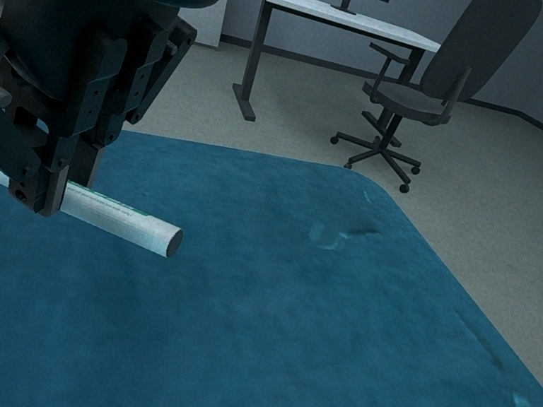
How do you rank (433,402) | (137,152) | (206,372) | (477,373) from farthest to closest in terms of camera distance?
(137,152) → (477,373) → (433,402) → (206,372)

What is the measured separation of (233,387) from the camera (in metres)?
0.204

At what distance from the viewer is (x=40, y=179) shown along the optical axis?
6.17 inches

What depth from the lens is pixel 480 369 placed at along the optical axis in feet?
0.875

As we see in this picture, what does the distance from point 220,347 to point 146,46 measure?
0.171 meters

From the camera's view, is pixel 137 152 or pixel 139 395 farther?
pixel 137 152

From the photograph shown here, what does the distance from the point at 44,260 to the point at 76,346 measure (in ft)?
0.228

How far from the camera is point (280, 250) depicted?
0.309 m

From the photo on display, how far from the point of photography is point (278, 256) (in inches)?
11.90

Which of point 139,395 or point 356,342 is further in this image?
point 356,342

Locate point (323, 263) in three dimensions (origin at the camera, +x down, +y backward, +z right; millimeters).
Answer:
(52, -312, 45)

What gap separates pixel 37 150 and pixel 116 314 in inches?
4.64

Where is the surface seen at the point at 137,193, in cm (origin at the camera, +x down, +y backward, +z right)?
(-0.9, -31.6, -11.8)

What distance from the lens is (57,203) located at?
176 millimetres

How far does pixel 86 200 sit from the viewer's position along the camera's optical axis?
0.588 ft

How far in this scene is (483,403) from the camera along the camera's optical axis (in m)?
0.244

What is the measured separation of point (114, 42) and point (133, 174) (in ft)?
0.765
